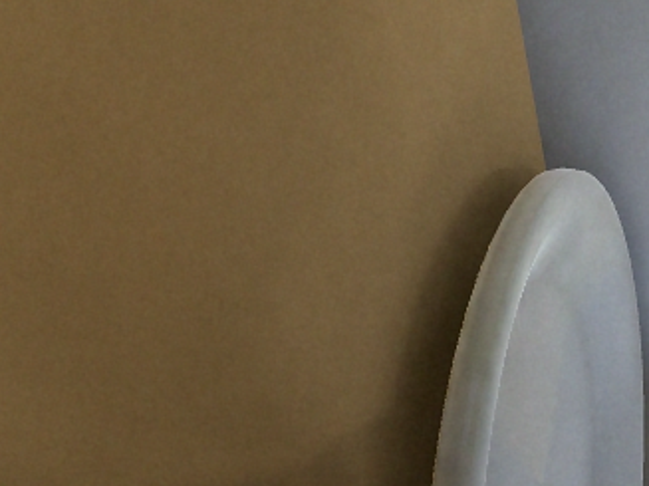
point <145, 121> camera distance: 9.7 cm
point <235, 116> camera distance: 11.1 cm
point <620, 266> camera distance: 24.8 cm
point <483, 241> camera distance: 19.4 cm
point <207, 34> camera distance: 10.6 cm
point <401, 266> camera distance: 15.4 cm
